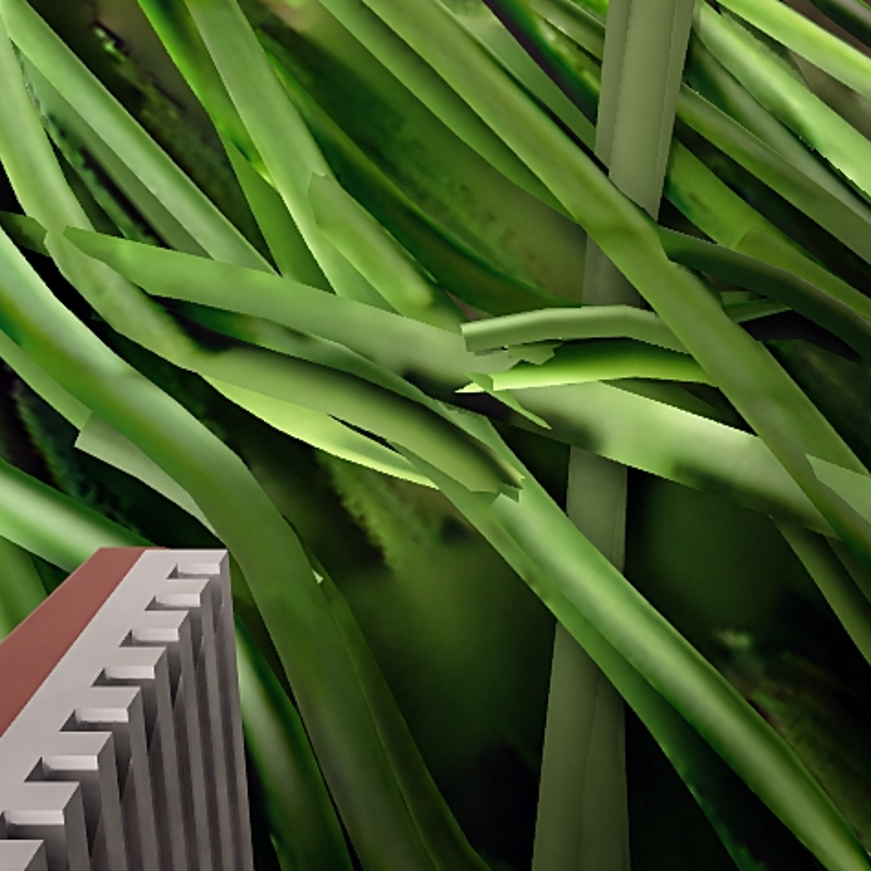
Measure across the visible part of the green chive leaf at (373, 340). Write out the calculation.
True span: about 6.9 cm
Edges: (64, 233), (802, 489)
Span in pixels = sqrt((802 - 64)^2 + (489 - 233)^2) = 781 px
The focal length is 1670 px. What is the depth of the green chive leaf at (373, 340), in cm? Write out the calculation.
Depth = focal length * true span / span in pixels = 1670 * 6.9 / 781 = 14.8 cm
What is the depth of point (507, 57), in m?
0.176
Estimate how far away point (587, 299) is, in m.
0.152
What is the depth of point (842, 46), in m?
0.161
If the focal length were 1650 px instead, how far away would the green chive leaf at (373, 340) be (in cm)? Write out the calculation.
Depth = focal length * true span / span in pixels = 1650 * 6.9 / 781 = 14.6 cm
